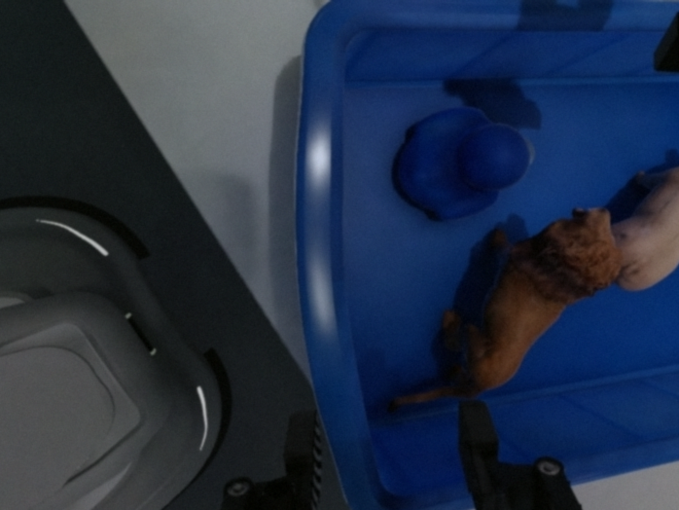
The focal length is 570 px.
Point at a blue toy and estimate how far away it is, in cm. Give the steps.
Pixel: (479, 164)
Opposite edges: (435, 214), (487, 118)
Span in the image = √((487 - 435)² + (214 - 118)²) = 109 px
Actual span ≈ 4.7 cm
Distance = focal length · actual span / span in the image = 570 · 4.7 / 109 = 24.6 cm
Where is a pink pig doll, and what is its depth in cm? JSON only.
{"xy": [661, 226], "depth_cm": 24.7}
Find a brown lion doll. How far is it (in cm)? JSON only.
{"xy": [515, 317], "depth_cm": 22.9}
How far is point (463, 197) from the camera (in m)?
0.25
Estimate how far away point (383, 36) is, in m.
0.19
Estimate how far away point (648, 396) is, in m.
0.28
